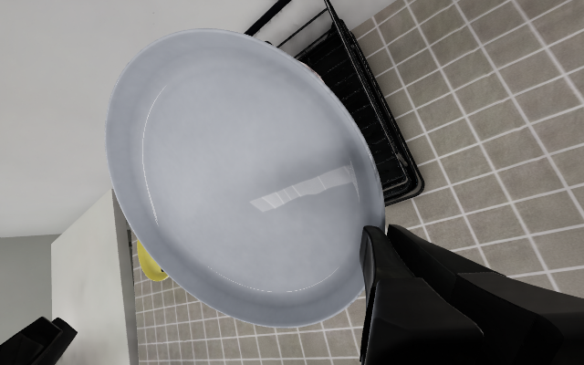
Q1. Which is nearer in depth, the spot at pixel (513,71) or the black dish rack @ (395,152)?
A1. the black dish rack @ (395,152)

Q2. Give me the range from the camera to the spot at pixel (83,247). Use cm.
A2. 88.7 cm

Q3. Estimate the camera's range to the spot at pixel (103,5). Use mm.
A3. 286 mm

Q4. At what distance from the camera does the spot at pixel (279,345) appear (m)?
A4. 0.411 m

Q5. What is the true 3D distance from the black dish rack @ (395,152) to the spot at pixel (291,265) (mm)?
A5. 148 mm

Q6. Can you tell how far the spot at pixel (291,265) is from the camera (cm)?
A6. 16.1 cm

